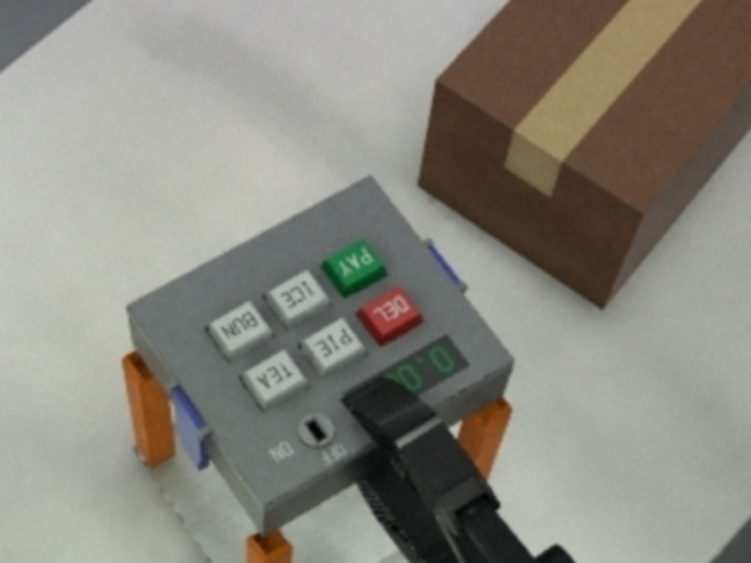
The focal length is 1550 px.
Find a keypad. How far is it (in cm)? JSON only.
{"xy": [268, 469], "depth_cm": 78.2}
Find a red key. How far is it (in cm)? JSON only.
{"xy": [378, 313], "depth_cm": 81.2}
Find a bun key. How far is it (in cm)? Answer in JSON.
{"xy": [243, 338], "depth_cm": 80.4}
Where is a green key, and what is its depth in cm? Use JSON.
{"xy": [355, 262], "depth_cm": 82.4}
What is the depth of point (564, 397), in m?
1.020
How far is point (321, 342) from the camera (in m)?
0.804
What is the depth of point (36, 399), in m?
1.009
